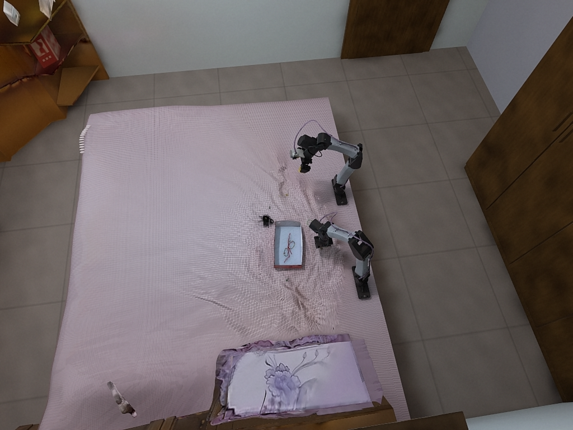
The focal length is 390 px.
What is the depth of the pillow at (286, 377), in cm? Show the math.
True span ≈ 79.0 cm
Endpoints: (214, 385), (374, 369)
Span in pixels = √((374 − 214)² + (385 − 369)²) = 161 px
Depth = focal length × true span / span in pixels = 390 × 79.0 / 161 = 191.4 cm
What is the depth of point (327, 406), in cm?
177.4
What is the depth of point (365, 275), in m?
2.163
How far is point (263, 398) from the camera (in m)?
1.792
